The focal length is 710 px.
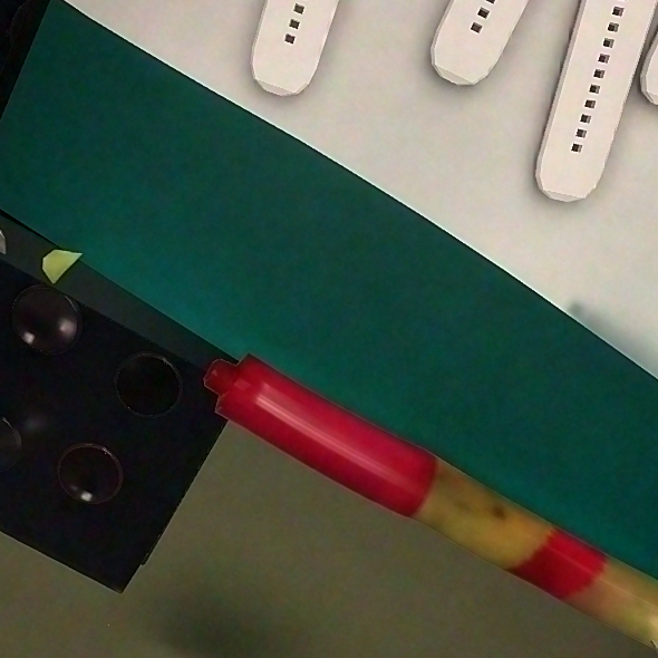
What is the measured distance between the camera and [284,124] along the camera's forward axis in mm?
228

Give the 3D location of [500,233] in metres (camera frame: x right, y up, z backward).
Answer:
(0.056, 0.031, -0.237)

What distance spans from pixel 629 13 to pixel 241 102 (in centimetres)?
12.0

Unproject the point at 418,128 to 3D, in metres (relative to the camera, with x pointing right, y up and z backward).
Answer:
(0.028, 0.064, -0.228)

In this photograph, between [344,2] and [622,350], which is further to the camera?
[622,350]

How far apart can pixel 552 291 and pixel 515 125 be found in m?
0.056

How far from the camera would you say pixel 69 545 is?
477mm

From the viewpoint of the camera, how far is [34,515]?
47.1cm

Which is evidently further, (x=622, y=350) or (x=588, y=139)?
(x=622, y=350)

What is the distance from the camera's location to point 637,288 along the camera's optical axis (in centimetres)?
24.1

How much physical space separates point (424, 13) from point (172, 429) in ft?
1.021

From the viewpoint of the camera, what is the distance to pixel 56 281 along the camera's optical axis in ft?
0.803

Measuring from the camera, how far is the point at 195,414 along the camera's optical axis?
1.472 ft

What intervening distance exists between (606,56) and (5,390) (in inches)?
15.35

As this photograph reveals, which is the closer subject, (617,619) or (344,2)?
(344,2)

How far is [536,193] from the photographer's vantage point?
9.17 inches

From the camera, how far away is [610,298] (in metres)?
0.242

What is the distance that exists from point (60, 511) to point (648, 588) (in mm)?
366

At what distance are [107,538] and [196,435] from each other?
0.099m

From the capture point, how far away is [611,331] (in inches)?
9.64

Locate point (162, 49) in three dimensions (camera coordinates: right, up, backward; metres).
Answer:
(-0.053, 0.088, -0.223)
